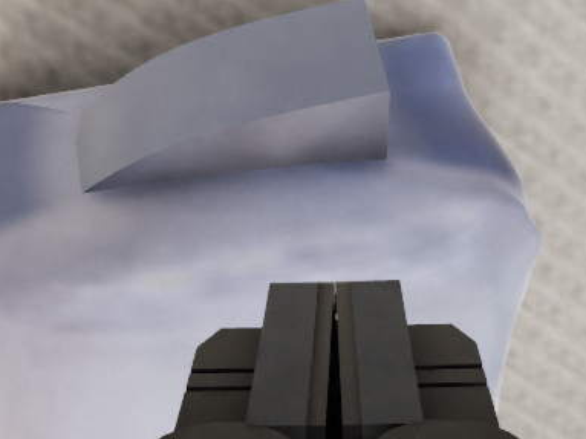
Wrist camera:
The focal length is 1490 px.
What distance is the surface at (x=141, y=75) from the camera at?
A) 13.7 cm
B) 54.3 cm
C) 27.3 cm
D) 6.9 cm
C
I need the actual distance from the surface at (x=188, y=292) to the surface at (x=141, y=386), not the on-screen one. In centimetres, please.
1.5 cm
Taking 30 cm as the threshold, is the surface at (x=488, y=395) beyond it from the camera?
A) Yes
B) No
B
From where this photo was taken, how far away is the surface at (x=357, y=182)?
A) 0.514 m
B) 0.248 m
B
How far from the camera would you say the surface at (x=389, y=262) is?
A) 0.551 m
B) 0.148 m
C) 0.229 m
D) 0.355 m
C
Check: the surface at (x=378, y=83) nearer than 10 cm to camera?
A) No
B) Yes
A
